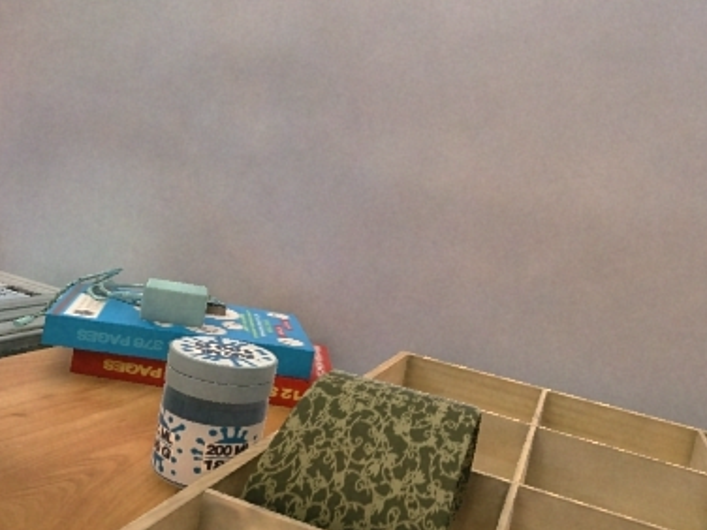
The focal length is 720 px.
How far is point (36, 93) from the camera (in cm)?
80.1
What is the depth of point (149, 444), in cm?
43.3
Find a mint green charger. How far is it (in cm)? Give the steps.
Pixel: (181, 299)
Opposite edges: (143, 298), (225, 310)
Size in the image = √((225 − 143)² + (310 − 298)²) = 83 px
Actual size ≈ 6.3 cm
Distance from the camera = focal length × actual size / size in the image = 720 × 6.3 / 83 = 54.7 cm
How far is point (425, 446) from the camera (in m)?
0.277
